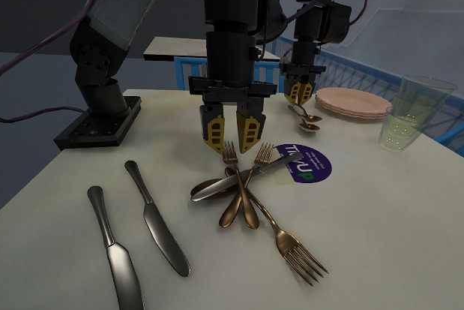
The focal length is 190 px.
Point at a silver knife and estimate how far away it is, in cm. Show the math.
Location: (228, 184)
Opposite edges: (190, 199), (236, 178)
Span in the image = sqrt((236 - 190)^2 + (199 - 178)^2) = 51 px
Real span: about 7.2 cm
Depth = focal length * real span / span in the image = 190 * 7.2 / 51 = 26.8 cm
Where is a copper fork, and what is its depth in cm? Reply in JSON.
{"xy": [283, 244], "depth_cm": 22.1}
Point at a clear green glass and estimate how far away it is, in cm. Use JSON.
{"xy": [400, 130], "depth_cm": 37.1}
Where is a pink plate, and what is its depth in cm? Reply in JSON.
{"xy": [367, 105], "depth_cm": 59.5}
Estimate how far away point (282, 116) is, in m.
0.514
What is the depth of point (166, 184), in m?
0.285
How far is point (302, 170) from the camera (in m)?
0.339
